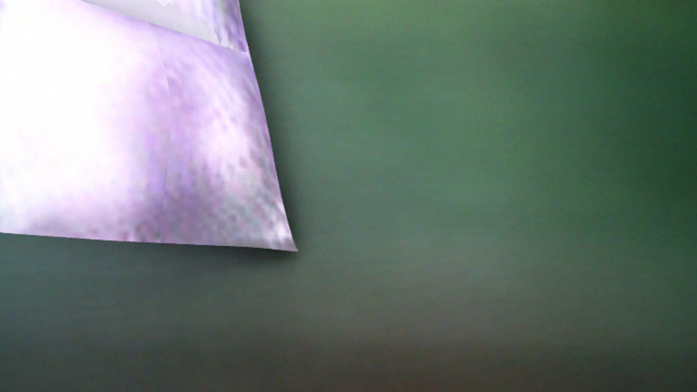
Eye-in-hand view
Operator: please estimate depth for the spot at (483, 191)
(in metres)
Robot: 0.270 m.
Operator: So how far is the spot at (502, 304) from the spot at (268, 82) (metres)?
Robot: 0.130 m.
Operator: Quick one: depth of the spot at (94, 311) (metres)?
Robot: 0.248 m.
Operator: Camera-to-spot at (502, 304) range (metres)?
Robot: 0.259 m.
